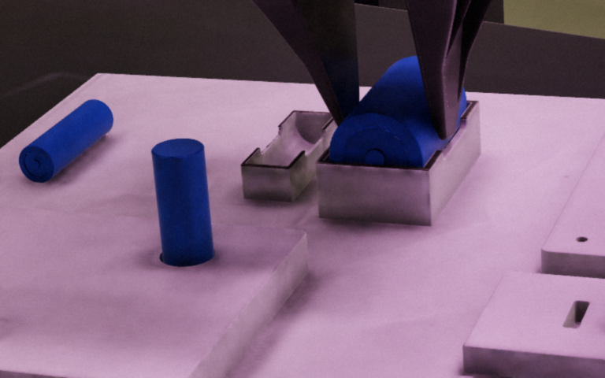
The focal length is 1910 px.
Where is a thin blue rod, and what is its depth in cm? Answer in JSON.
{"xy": [66, 140], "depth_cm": 69.3}
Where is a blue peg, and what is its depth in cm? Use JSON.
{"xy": [180, 180], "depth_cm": 56.9}
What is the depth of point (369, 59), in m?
0.81
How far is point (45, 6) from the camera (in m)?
0.92
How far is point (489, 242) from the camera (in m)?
0.61
